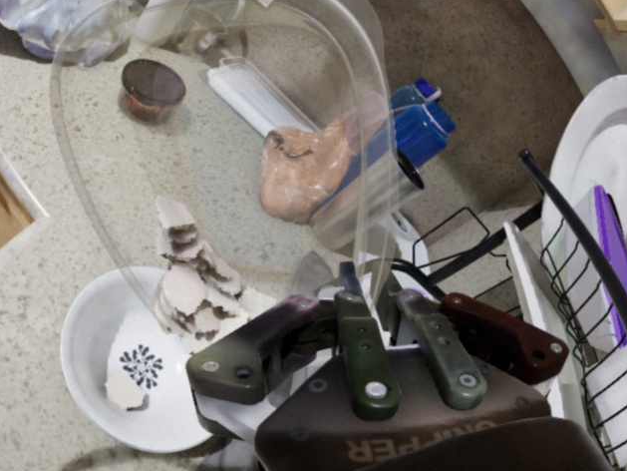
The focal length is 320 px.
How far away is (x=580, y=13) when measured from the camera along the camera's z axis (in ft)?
0.891

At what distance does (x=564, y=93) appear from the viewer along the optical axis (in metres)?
0.504

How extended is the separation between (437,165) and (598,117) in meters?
0.509

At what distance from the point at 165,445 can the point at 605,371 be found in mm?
315

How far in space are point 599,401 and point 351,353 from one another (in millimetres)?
201

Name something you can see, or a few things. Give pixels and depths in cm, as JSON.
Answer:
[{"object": "clear bowl", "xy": [136, 129], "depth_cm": 15.0}, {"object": "white chunk", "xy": [126, 394], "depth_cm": 20.6}, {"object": "black dish rack", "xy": [609, 278], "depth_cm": 11.7}]

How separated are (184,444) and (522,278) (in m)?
0.294

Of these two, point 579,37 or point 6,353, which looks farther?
point 579,37

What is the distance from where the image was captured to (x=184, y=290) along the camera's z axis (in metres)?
0.186

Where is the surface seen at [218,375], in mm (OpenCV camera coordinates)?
(-26, 38, 78)

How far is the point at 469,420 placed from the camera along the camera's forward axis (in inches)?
2.54

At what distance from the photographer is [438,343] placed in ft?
0.286

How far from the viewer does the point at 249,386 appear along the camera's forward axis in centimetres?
7.6

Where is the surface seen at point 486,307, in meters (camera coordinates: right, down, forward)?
(0.070, 0.030, 0.112)

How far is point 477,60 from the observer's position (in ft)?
1.768

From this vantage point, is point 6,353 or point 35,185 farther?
point 35,185

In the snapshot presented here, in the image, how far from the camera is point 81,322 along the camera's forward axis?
18.5 cm

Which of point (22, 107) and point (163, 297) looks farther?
point (22, 107)
